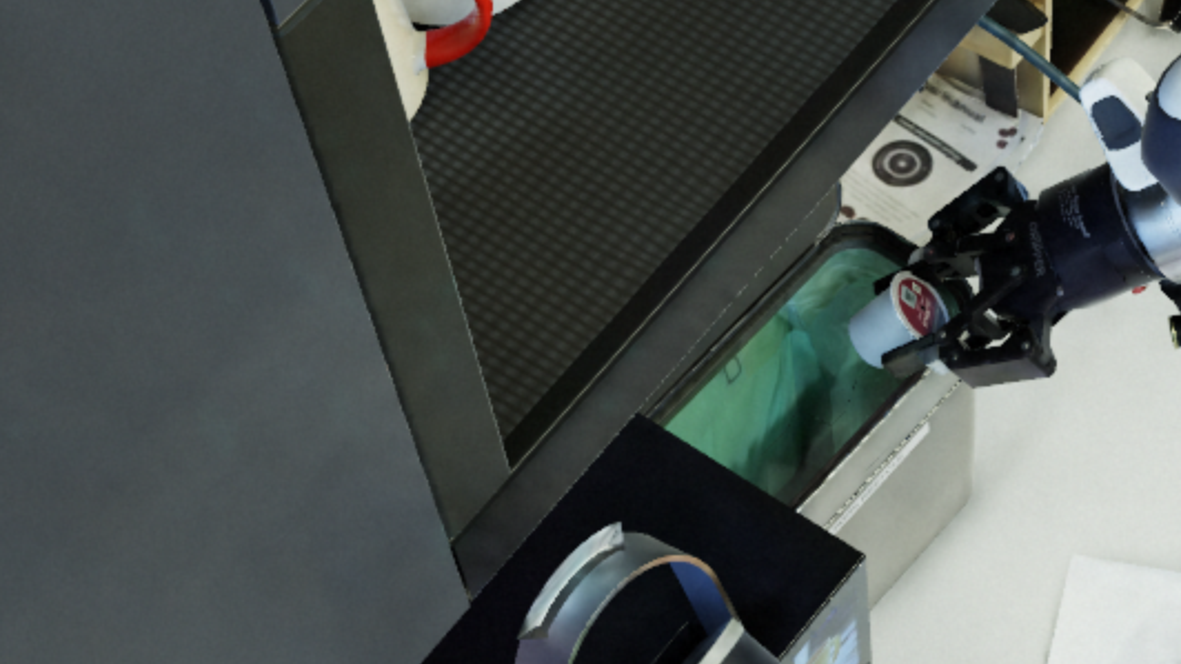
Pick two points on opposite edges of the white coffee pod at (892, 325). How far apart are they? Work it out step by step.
True size ≈ 6.0 cm
Edge pixels: (861, 355), (932, 288)
Size in the image = √((932 − 861)² + (355 − 288)²) = 98 px
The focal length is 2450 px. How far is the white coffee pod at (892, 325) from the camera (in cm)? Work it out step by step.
Depth = focal length × true size ÷ size in the image = 2450 × 6.0 ÷ 98 = 150.0 cm
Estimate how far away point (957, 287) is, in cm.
153.2
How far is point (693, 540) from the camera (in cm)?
131.6
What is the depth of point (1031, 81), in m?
1.821
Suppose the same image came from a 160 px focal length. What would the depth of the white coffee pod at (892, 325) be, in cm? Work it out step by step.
Depth = focal length × true size ÷ size in the image = 160 × 6.0 ÷ 98 = 9.8 cm
